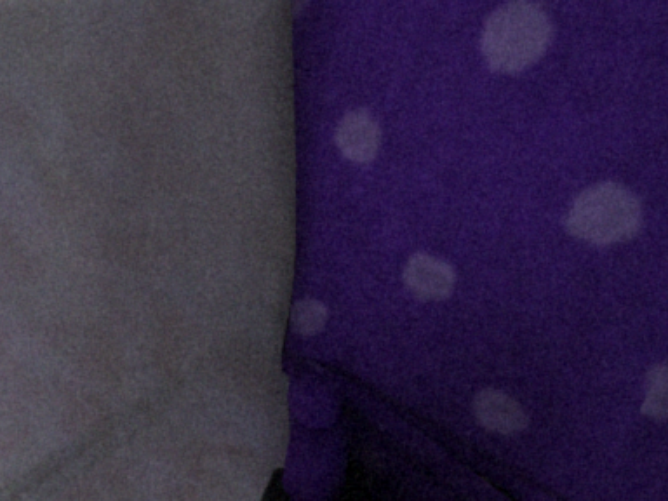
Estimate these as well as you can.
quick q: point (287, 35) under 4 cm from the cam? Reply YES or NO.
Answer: NO.
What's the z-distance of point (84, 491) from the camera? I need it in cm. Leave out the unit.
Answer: 19.5
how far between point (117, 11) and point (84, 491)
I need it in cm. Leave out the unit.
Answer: 19.8
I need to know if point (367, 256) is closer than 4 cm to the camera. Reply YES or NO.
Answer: NO.
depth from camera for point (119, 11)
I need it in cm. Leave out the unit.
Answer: 9.6
